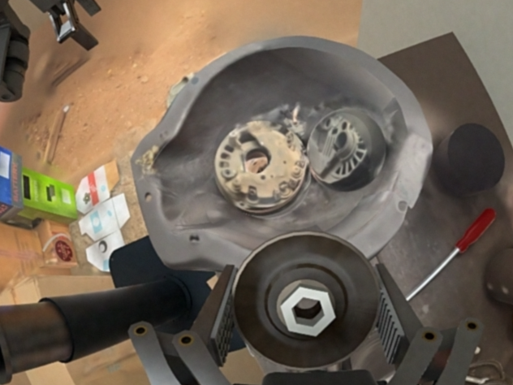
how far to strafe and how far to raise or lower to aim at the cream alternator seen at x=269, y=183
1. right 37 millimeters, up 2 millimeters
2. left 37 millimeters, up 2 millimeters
2
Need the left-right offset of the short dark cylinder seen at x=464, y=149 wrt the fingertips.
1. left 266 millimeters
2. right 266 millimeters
2
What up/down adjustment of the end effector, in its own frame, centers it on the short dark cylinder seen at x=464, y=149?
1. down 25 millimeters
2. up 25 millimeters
2
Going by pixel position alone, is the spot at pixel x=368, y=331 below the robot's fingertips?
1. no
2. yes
2
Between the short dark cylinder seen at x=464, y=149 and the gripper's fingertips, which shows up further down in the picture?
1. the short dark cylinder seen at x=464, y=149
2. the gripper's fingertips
2
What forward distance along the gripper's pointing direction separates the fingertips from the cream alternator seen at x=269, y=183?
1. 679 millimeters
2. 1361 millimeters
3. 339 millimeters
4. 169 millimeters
4
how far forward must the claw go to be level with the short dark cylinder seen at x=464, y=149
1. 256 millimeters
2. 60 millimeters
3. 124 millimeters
1
